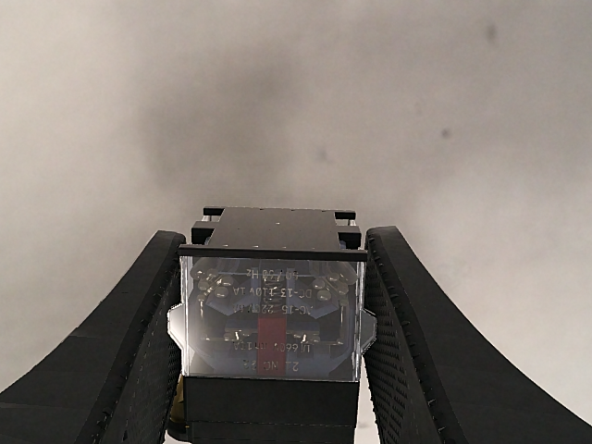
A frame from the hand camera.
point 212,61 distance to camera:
14.4 centimeters
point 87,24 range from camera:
14.0 centimeters
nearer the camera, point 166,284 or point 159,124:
point 166,284
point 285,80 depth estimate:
14.6 centimeters
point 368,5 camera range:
13.8 centimeters
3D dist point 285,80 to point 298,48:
0.8 centimeters
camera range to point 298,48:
14.2 centimeters
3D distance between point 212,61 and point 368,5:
3.9 centimeters
